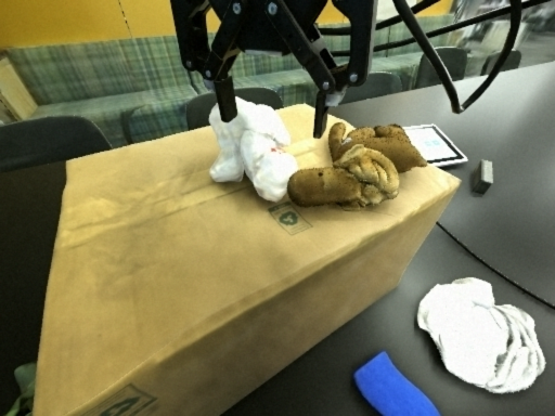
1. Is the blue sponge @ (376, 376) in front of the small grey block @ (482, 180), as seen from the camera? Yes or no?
Yes
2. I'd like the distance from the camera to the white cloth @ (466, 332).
Roughly 15.2 inches
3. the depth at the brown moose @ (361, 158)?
Roughly 9.9 inches
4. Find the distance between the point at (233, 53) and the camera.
Roughly 7.6 inches
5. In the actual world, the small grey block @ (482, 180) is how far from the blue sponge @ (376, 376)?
Roughly 25.1 inches
